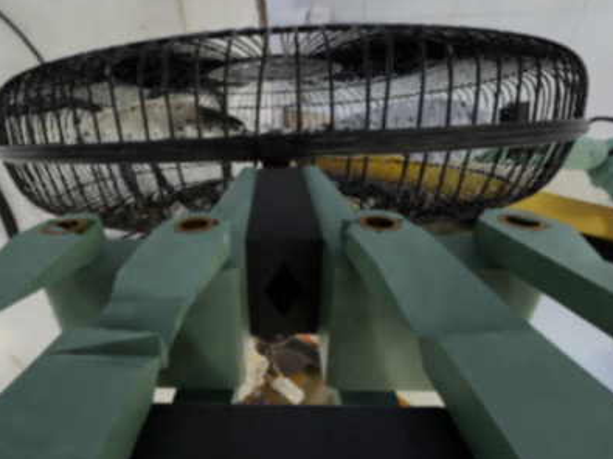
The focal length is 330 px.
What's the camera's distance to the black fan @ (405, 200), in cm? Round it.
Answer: 30
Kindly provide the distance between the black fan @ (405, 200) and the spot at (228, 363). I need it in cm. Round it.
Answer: 27
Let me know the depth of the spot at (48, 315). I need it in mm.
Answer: 433
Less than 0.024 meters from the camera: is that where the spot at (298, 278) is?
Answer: no
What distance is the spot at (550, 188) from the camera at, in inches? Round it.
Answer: 54
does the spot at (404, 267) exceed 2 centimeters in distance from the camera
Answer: yes
